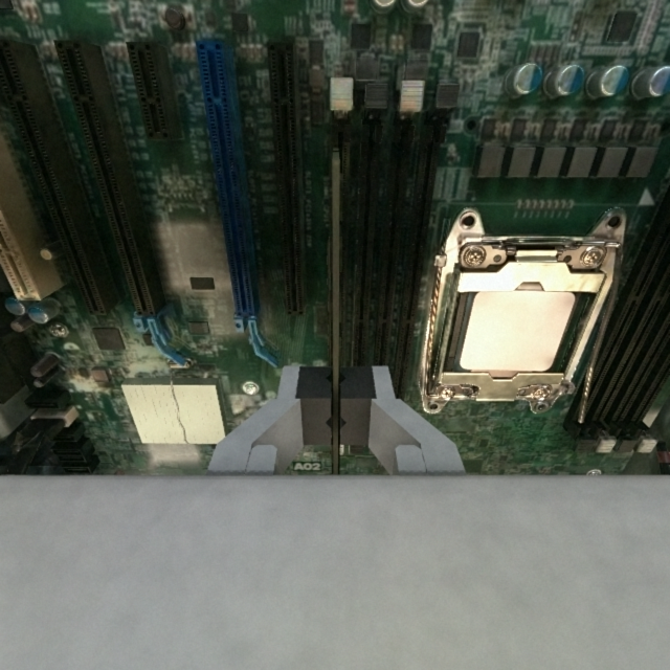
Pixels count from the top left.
Query: More than 30 centimetres between the camera and the silver processor chip at x=532, y=336? (Y/N)
Result: N.
Query: What's the camera's distance to point x=354, y=370?
Result: 10.8 centimetres.
Query: how far away is point x=76, y=201 from the camera in this shot
Result: 13.4 centimetres.
Query: When you look at this photo, can you tell me which of the two, point x=444, y=608 or point x=20, y=228, is positioned farther away from the camera that took it?
Result: Point x=20, y=228.
Query: Distance between point x=20, y=228 and point x=479, y=375 please
Result: 19.5 centimetres.
